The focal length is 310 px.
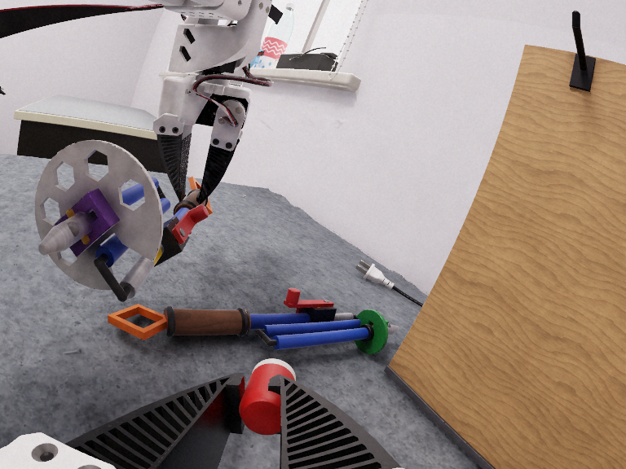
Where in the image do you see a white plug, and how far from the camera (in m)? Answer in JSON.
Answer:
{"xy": [372, 272], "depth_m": 0.389}

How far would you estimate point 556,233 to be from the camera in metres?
0.135

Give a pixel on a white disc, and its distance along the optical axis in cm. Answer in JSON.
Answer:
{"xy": [100, 197], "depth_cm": 10.1}

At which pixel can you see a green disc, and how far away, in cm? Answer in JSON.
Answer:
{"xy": [381, 324], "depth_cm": 22.7}

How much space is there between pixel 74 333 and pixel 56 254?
0.221ft

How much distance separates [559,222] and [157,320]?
0.243 m

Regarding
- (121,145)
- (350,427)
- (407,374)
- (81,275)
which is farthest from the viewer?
(121,145)

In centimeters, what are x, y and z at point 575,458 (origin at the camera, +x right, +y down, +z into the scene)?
(14.5, 12.3, 9.7)

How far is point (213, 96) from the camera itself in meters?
0.199

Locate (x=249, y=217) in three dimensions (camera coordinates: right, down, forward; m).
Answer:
(-0.095, -0.025, 0.461)

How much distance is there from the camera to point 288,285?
0.306m

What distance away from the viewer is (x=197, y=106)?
0.629 feet

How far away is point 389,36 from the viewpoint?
0.469 m

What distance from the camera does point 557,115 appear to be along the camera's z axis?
0.443 feet

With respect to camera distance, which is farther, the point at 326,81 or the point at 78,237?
the point at 326,81

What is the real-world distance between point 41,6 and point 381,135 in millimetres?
469

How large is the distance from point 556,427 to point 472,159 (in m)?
0.339

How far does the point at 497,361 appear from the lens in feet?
0.502

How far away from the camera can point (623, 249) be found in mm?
102
